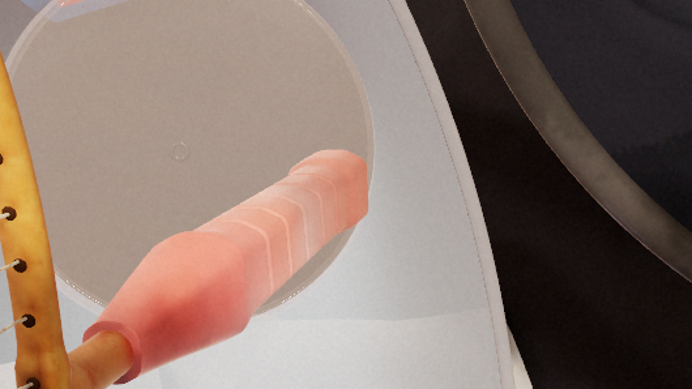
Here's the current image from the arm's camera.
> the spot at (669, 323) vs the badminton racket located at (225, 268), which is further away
The spot at (669, 323) sits farther back.
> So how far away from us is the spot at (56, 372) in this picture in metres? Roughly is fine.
The depth is 0.17 m.
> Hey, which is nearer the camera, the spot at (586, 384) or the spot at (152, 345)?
It's the spot at (152, 345).
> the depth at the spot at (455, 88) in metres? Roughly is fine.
Around 0.48 m.
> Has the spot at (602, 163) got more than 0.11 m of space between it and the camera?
Yes
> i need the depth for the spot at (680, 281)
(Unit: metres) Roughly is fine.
Around 0.50 m.
